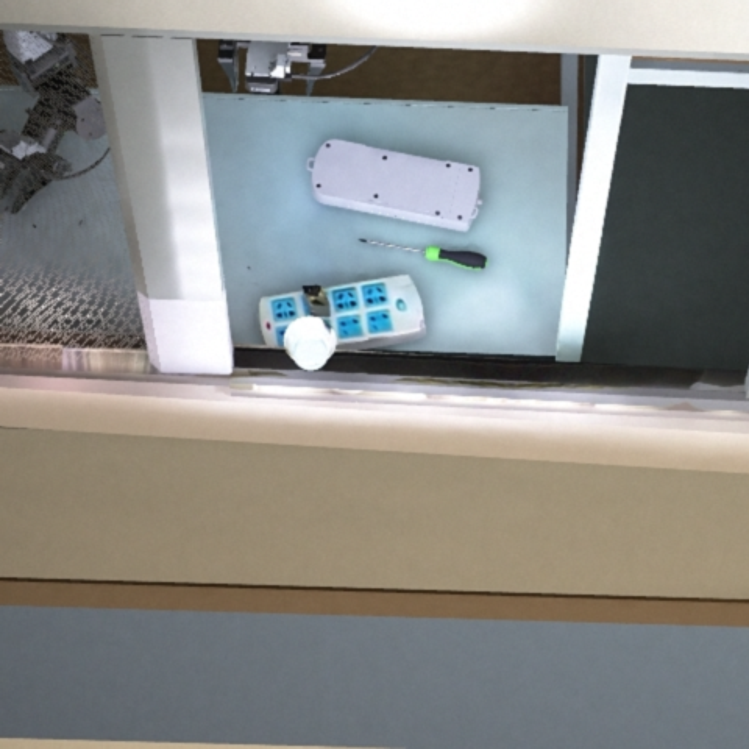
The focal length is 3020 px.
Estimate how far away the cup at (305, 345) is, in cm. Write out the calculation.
Real size ≈ 7.0 cm
Endpoints: (293, 358), (328, 323)
Size in the image = √((328 - 293)² + (358 - 323)²) = 49 px
Distance = focal length · real size / size in the image = 3020 · 7.0 / 49 = 431.4 cm
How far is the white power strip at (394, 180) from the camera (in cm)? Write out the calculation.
Real size ≈ 9.7 cm
Endpoints: (387, 216), (400, 153)
Size in the image = √((400 - 387)² + (216 - 153)²) = 64 px
Distance = focal length · real size / size in the image = 3020 · 9.7 / 64 = 457.7 cm
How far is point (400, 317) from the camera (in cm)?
433.7
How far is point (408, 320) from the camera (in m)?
4.34
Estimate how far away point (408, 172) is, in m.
4.42
